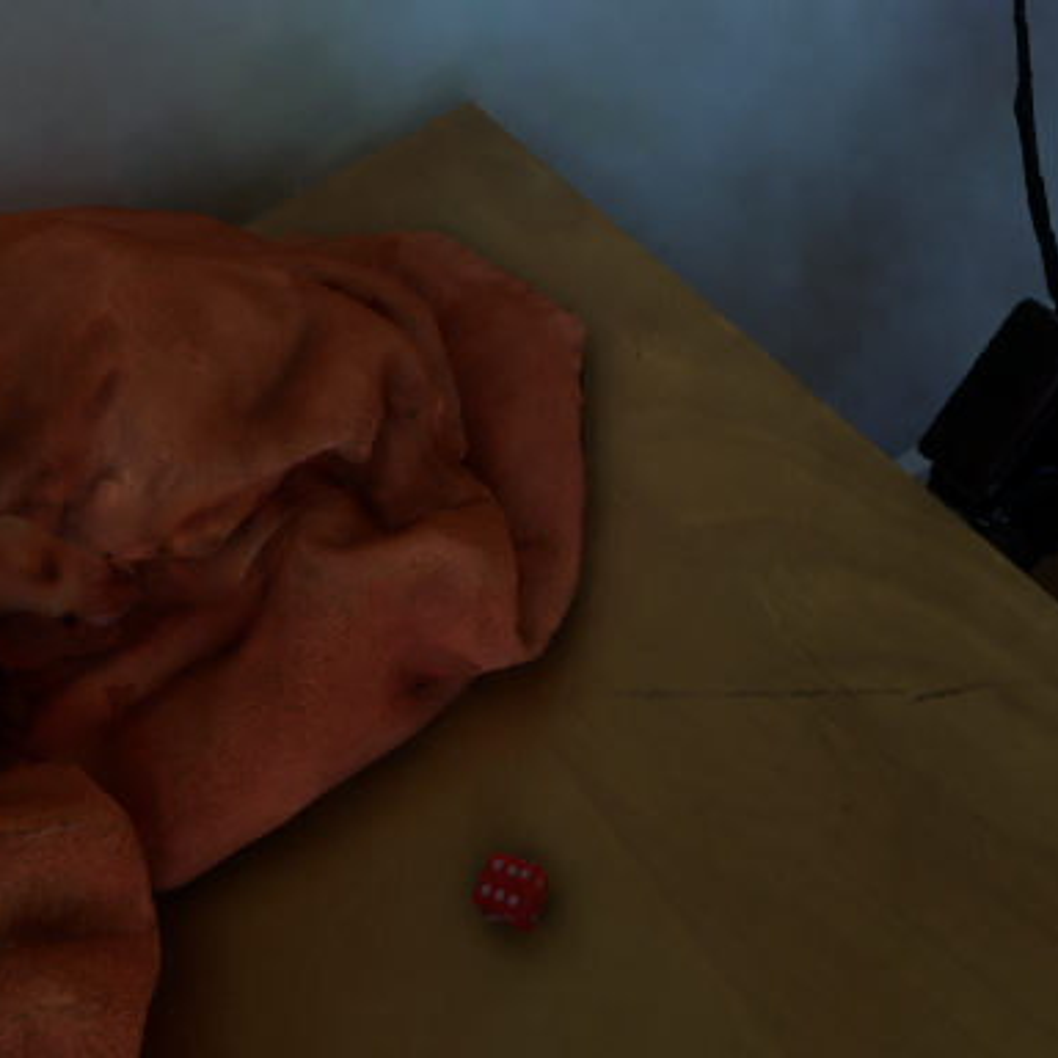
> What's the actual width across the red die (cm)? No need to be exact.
2
